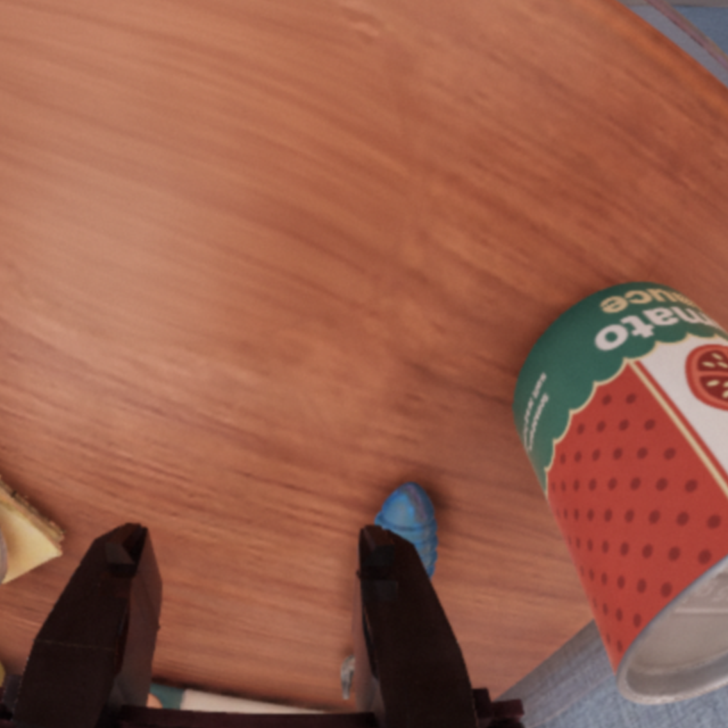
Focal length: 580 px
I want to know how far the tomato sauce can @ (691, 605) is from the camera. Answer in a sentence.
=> From the lens, the tomato sauce can @ (691, 605) is about 9.2 cm away.
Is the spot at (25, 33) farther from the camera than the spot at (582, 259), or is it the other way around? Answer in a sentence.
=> Of the spot at (25, 33) and the spot at (582, 259), the camera is farther from the spot at (582, 259).
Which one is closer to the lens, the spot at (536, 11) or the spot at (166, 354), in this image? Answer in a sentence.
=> Looking at the spot at (536, 11) and the spot at (166, 354), the camera sits closer to the spot at (536, 11).
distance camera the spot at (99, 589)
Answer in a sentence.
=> The spot at (99, 589) has a depth from the camera of 9.1 cm.
